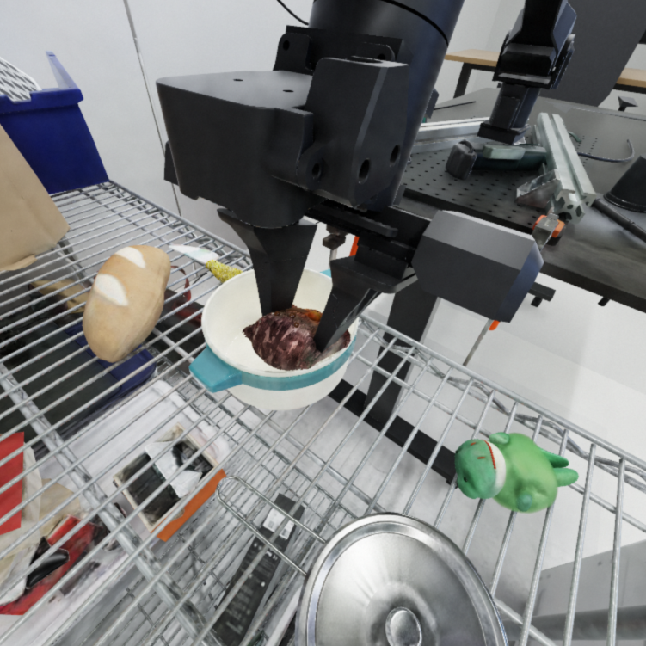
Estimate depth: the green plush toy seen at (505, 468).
214 mm
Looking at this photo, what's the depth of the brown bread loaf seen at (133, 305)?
275 mm
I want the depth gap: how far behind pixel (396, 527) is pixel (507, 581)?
604 mm
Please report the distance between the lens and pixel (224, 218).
161 mm
